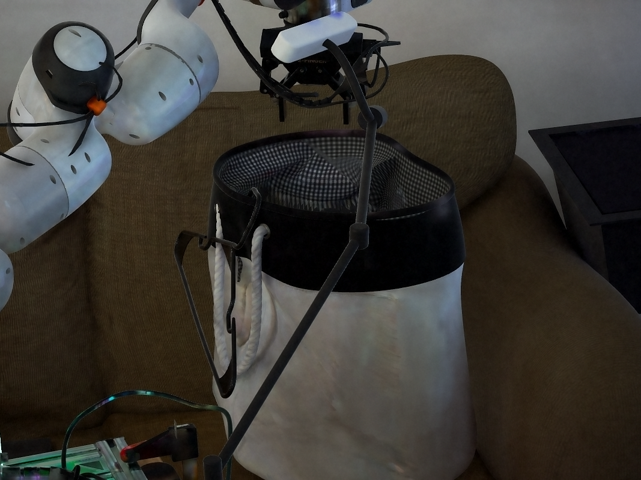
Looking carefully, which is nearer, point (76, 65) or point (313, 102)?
point (76, 65)

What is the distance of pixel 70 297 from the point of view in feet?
14.069

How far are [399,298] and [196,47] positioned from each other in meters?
0.518

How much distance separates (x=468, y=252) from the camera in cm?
429.2

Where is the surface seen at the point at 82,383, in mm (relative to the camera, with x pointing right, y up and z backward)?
(-367, -222, -4295)

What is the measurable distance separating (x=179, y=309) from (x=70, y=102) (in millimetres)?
863

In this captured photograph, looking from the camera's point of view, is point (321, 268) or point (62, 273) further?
point (62, 273)

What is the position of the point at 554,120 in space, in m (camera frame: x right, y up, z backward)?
(0.399, 0.204, -4.759)

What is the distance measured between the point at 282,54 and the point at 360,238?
0.322 metres

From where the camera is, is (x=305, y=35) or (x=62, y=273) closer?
(x=305, y=35)

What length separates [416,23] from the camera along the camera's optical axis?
4626mm

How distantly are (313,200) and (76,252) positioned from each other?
409 millimetres

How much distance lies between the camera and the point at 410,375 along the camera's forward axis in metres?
3.961

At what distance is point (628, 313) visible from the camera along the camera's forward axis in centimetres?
397.3

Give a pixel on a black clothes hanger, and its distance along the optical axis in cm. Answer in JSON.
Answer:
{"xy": [226, 386], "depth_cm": 383.1}

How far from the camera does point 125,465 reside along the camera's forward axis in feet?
11.792

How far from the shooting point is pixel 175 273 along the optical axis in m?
4.269

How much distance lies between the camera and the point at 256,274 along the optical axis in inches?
154.58
